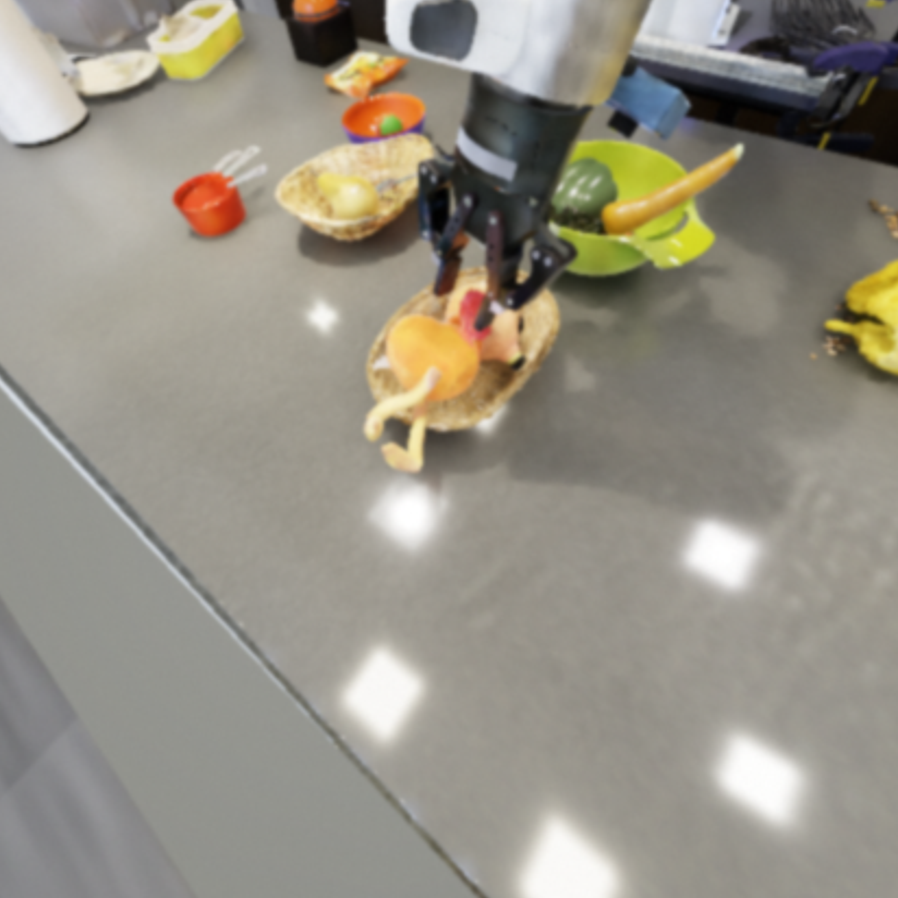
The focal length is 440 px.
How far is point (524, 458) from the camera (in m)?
0.438
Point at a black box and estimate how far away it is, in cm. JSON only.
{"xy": [325, 31], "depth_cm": 89.1}
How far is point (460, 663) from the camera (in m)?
0.352
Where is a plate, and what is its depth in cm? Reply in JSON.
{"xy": [140, 73], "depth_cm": 98.3}
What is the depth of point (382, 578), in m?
0.391
